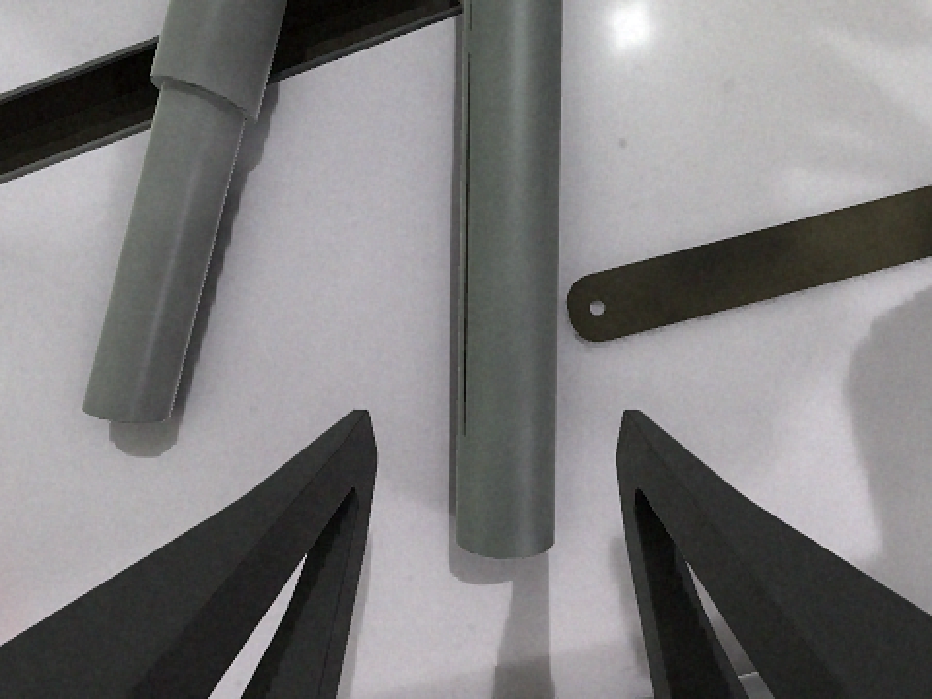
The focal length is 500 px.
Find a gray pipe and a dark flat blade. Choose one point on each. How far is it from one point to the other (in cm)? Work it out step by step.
Gray pipe: at (488, 420), depth ≈ 12.8 cm
Dark flat blade: at (734, 266), depth ≈ 15.3 cm
Difference across the image ≈ 8.6 cm
Depth difference = 15.3 - 12.8 = 2.5 cm
Straight-line distance = √(difference across the image² + depth difference²) = √(8.6² + 2.5²) = 9.0 cm
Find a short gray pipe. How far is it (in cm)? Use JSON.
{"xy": [142, 340], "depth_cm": 13.5}
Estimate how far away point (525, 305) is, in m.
0.128
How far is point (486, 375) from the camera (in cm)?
12.8
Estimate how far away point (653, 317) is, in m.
0.153
